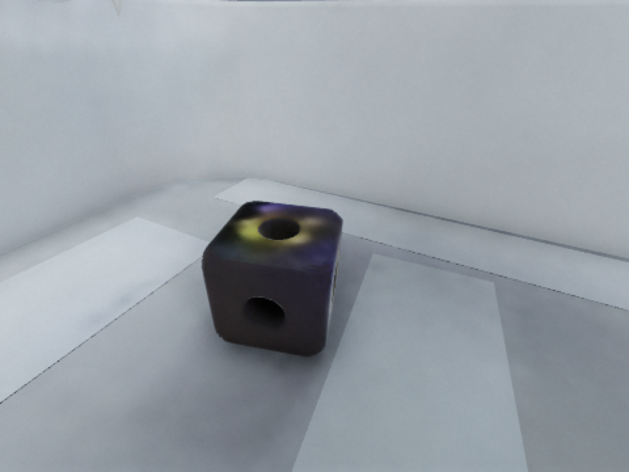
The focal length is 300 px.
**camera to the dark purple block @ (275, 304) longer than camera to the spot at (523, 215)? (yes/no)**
No.

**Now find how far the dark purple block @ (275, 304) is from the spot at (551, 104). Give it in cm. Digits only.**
14.3

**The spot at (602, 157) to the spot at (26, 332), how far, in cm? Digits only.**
22.6

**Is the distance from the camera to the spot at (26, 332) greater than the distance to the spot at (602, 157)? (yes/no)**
No.

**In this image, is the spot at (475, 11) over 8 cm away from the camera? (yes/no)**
Yes.

